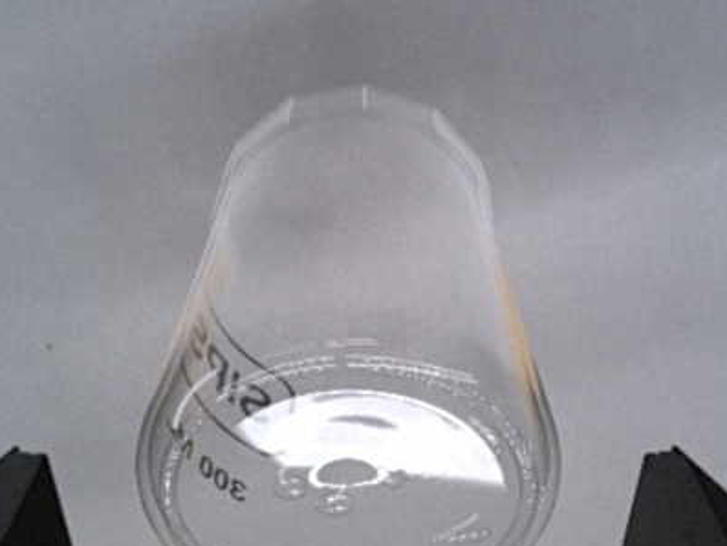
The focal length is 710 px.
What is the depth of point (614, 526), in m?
0.264
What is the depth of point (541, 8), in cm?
17.7
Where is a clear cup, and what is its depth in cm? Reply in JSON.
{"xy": [341, 250], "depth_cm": 11.9}
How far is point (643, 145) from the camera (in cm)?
19.4
